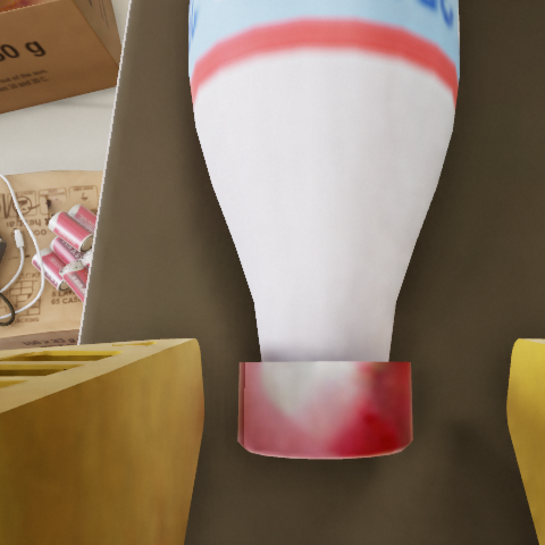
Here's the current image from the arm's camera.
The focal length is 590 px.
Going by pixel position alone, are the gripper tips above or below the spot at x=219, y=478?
Above
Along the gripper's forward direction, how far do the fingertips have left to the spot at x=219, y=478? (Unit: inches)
0.3 in
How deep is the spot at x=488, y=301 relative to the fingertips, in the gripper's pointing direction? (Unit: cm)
2.5 cm
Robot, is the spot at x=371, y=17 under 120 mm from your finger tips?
Yes
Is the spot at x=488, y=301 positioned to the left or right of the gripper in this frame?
Right
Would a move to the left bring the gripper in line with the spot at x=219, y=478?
Yes
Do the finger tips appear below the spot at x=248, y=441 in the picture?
No
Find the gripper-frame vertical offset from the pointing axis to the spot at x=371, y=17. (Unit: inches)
Up: 2.0 in
